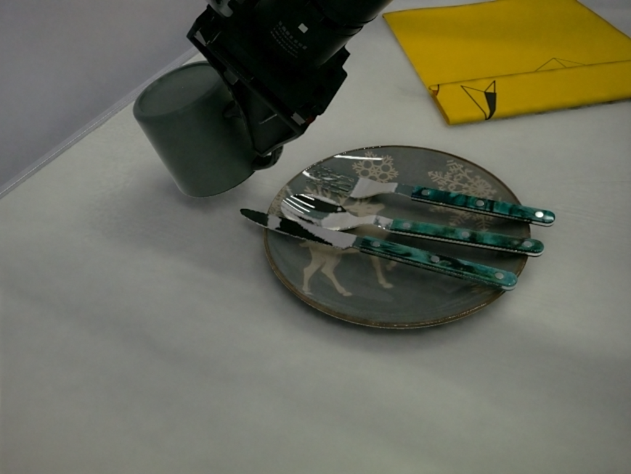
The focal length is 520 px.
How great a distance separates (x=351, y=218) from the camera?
45.0cm

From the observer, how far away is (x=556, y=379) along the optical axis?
1.120 ft

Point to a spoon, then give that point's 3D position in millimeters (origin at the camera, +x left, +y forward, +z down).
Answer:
(307, 205), at (7, 468, -28)

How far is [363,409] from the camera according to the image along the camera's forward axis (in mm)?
337

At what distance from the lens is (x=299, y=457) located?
0.319 metres

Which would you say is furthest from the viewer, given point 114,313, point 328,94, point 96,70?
point 96,70

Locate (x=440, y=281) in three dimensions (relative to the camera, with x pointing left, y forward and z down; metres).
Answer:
(-0.096, 0.400, 0.034)

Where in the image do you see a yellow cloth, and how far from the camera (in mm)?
(525, 67), 635 mm

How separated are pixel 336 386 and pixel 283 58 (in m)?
0.216

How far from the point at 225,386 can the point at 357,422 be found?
0.305 feet

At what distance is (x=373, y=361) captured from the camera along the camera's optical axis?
36.2 centimetres

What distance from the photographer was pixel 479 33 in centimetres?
71.3

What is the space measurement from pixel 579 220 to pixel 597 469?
21.6 centimetres

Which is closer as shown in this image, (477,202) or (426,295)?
(426,295)

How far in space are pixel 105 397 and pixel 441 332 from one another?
0.783 ft

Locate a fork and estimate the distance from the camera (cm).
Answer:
(514, 213), 41.9 cm

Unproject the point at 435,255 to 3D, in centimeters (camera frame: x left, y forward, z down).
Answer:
(-9.0, 39.2, 1.4)

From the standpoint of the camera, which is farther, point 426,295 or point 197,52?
point 197,52

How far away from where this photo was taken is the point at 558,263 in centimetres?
41.2

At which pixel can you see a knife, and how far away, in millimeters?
(297,230), 431 millimeters

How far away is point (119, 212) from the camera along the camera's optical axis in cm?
50.3
